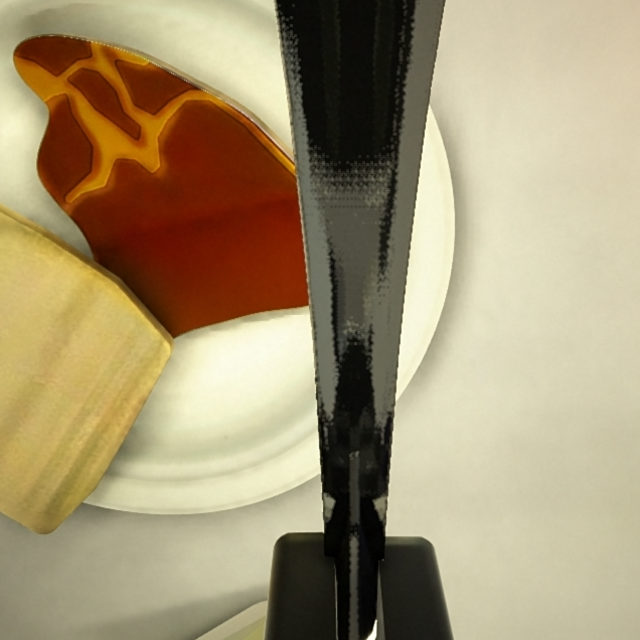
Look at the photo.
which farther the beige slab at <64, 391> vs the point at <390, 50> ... The beige slab at <64, 391>
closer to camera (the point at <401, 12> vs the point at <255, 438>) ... The point at <401, 12>
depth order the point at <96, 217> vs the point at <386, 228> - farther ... The point at <96, 217>
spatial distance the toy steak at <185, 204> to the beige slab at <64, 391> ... 0.057 m
